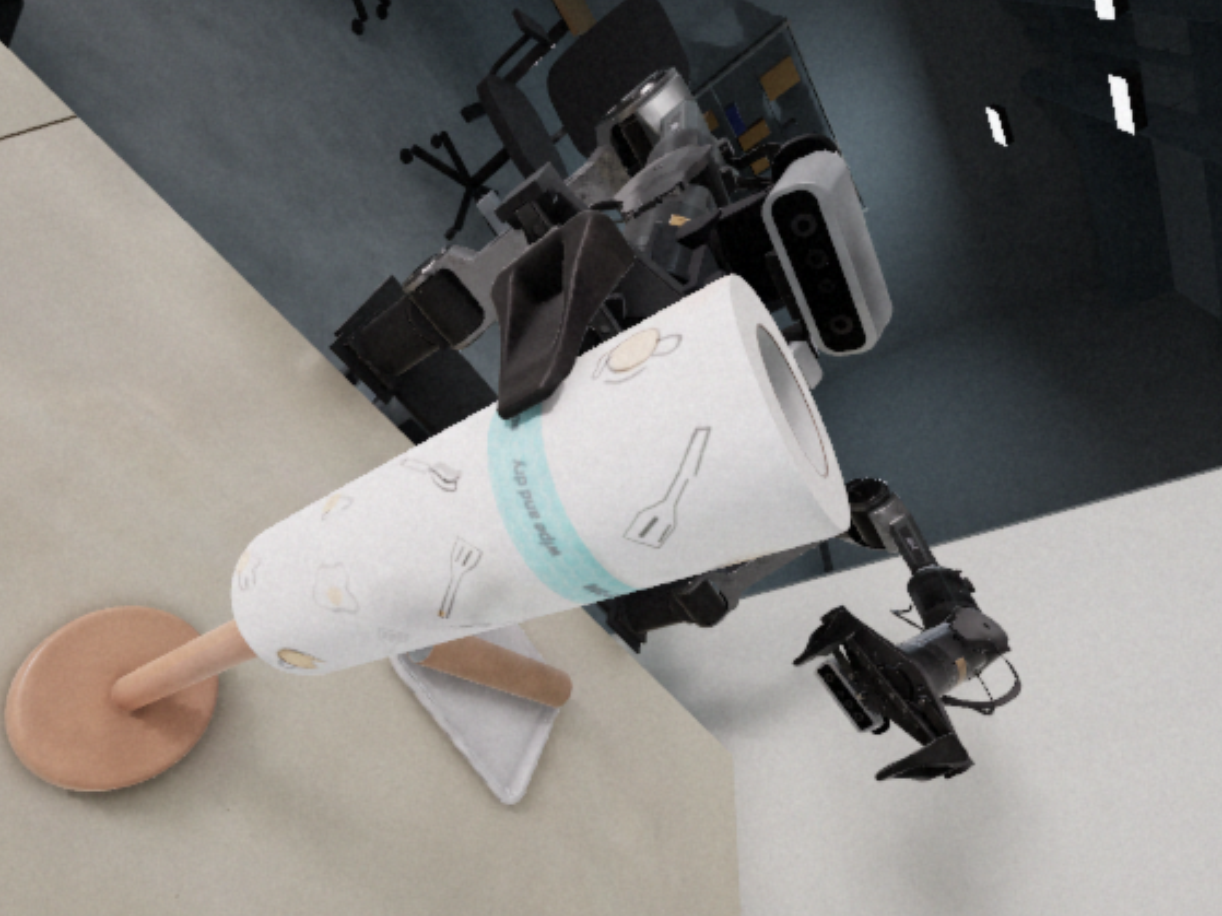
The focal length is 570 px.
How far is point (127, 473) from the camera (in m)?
0.494
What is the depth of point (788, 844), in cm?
103.1
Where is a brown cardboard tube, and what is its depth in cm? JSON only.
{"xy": [543, 678], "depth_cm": 73.9}
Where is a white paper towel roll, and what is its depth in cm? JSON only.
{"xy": [621, 473], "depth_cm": 15.3}
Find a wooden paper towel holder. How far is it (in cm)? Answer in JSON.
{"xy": [110, 691], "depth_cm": 41.2}
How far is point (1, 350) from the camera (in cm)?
45.4
